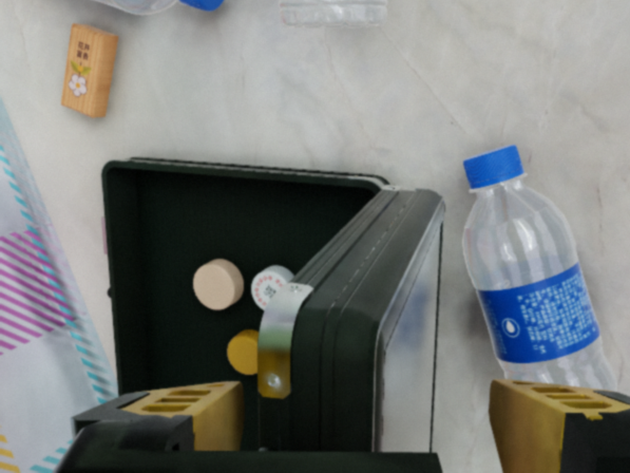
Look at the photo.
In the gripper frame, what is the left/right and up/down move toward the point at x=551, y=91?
right: 0.110 m; up: 0.083 m
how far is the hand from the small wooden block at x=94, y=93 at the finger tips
~0.344 m
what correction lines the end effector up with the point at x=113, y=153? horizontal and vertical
left: 0.177 m; up: 0.030 m
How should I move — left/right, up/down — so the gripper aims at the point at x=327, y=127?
left: 0.015 m; up: 0.057 m
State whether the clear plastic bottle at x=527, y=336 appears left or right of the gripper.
right
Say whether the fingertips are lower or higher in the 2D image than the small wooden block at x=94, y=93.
lower
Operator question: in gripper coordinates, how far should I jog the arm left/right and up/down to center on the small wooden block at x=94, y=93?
left: 0.182 m; up: 0.075 m
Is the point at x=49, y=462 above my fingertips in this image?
no
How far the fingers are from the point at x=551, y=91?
~0.230 m
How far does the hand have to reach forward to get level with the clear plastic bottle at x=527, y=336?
~0.128 m
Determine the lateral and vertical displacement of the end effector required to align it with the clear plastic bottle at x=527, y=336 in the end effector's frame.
right: 0.090 m; down: 0.040 m
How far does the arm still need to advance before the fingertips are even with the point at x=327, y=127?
~0.233 m
